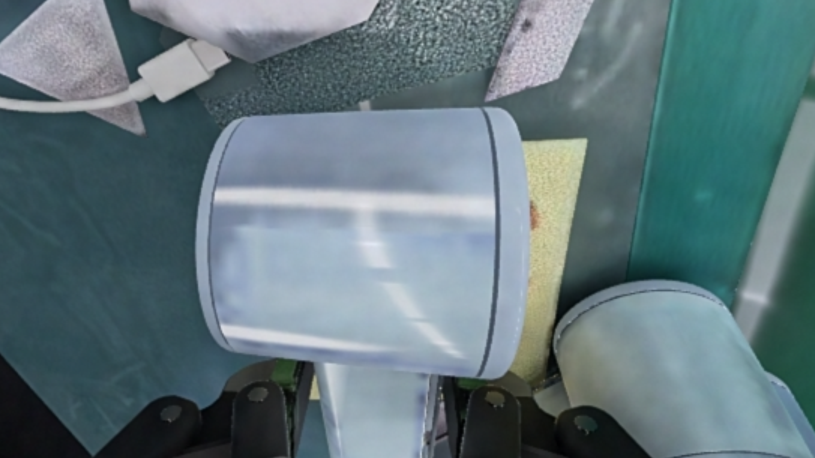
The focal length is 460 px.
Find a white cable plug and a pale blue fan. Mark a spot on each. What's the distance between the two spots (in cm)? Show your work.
White cable plug: at (191, 66), depth ≈ 12.2 cm
Pale blue fan: at (439, 209), depth ≈ 7.9 cm
Gap in the image plane ≈ 7.0 cm
Depth gap = 12.2 - 7.9 = 4.3 cm
Straight-line distance = √(gap in the image plane² + depth gap²) = √(7.0² + 4.3²) = 8.2 cm
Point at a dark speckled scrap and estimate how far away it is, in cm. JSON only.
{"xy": [401, 47], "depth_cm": 12.3}
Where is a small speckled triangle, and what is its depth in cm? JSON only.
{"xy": [54, 56], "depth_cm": 12.7}
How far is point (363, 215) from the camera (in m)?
0.080
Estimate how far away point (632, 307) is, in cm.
15.0
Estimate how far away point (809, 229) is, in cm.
17.5
